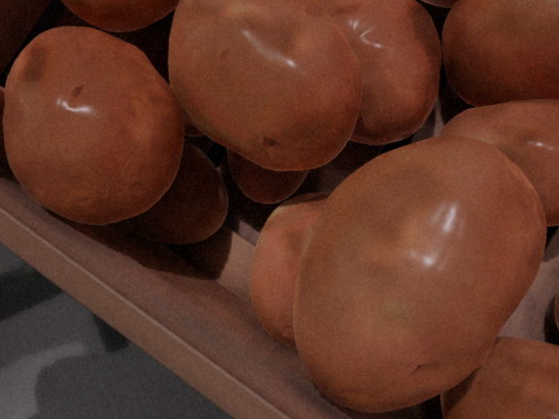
Operator: Tell me how far into the scene the spot at (507, 202) sits, measured from the camera. Answer in inches. Just the number.
Robot: 5.5
Operator: What is the distance between the spot at (148, 38) and the large brown potato @ (407, 335), measured point to point? Answer in inches. Just the number.
Robot: 6.3
Operator: the spot at (95, 177) or the large brown potato @ (407, 335) nearer to camera
Robot: large brown potato @ (407, 335)
Operator: Report the depth value at the spot at (471, 113). Answer in inches. Just the number.
Robot: 8.3
Operator: The spot at (339, 253) closer than the spot at (148, 38)? Reply YES or NO.
Robot: YES
